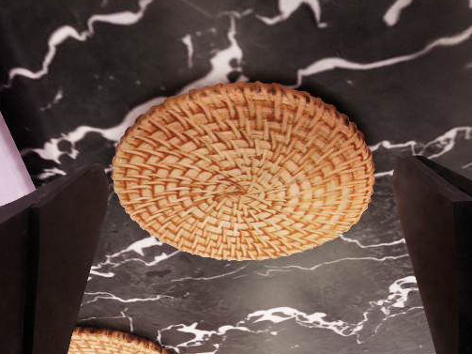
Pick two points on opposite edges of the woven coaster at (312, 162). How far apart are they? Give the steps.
Actual size ≈ 9.7 cm
Opposite edges: (111, 170), (374, 170)
Size in pixels = 374 − 111 = 263 px
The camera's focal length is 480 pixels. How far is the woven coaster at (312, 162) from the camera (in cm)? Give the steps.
Distance = focal length × actual size / size in pixels = 480 × 9.7 / 263 = 17.7 cm
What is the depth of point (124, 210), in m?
0.204
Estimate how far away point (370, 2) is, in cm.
13.8
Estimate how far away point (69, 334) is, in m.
0.128
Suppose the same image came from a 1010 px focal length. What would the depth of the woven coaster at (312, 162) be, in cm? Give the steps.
Distance = focal length × actual size / size in pixels = 1010 × 9.7 / 263 = 37.3 cm
